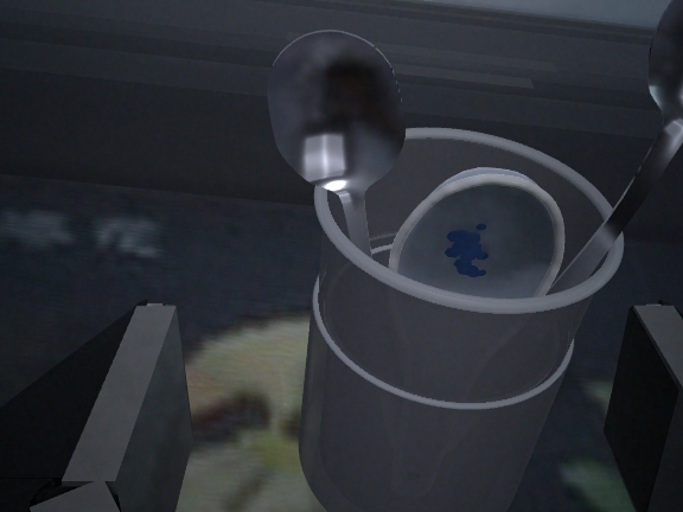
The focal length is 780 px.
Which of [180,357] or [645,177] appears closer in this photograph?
[180,357]

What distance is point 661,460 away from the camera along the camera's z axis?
10.8cm

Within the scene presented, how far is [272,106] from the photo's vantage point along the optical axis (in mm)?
184

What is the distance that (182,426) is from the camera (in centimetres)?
12.3

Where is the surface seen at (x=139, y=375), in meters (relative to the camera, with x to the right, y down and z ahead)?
(-0.027, 0.016, 0.104)

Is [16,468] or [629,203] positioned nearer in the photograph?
[16,468]

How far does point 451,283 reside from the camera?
212 mm

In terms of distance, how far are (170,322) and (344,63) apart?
9.1cm

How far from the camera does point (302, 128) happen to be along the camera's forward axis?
0.192 m

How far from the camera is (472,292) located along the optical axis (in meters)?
0.213

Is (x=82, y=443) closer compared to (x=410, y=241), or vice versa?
(x=82, y=443)

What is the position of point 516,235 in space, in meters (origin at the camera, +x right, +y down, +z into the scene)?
(0.044, -0.005, 0.194)

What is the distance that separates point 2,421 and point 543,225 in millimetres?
129

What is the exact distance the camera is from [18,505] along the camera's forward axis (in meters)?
0.085

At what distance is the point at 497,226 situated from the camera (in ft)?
0.637

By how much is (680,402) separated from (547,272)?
91 mm
